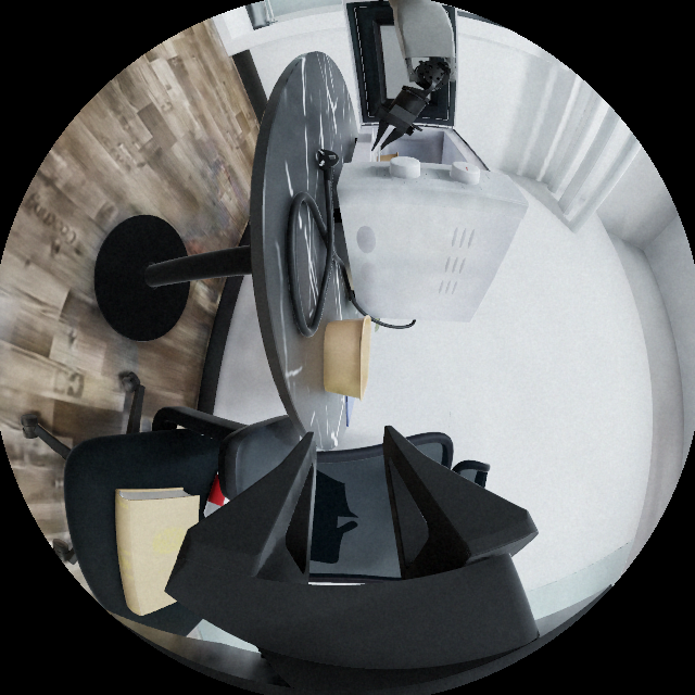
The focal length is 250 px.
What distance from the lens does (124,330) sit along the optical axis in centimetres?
54.5

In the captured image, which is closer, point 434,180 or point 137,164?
point 434,180

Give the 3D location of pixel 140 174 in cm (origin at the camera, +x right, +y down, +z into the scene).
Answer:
(-69.7, -58.3, 46.7)

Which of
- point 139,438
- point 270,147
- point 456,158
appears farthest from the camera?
point 456,158

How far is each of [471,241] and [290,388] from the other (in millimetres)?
295

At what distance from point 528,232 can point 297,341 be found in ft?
4.77

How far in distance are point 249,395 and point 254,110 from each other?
167.9cm

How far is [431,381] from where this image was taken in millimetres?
859

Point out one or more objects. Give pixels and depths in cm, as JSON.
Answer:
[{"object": "black power cord", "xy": [326, 166], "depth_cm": 22.0}, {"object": "tan container", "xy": [352, 368], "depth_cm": 30.1}]

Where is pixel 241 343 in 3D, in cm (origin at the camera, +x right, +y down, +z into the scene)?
(-45.8, -1.6, 99.8)

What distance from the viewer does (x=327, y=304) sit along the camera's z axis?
315mm

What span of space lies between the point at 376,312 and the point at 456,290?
6.43 inches

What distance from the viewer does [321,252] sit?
0.27 m

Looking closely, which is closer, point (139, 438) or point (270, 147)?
point (270, 147)

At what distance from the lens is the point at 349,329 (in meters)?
0.30

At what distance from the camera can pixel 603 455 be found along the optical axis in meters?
0.63

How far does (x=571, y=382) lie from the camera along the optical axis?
763 mm

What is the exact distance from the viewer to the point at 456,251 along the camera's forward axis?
1.012ft
